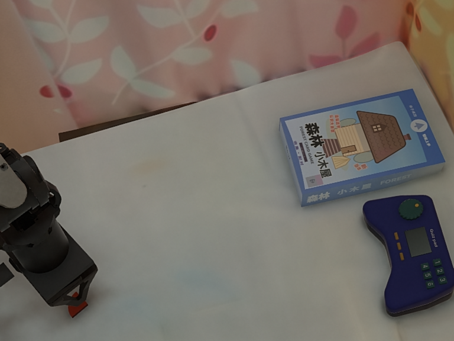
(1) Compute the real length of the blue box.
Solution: about 19.1 cm
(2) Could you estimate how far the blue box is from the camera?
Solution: about 102.4 cm
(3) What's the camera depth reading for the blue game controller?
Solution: about 88.6 cm
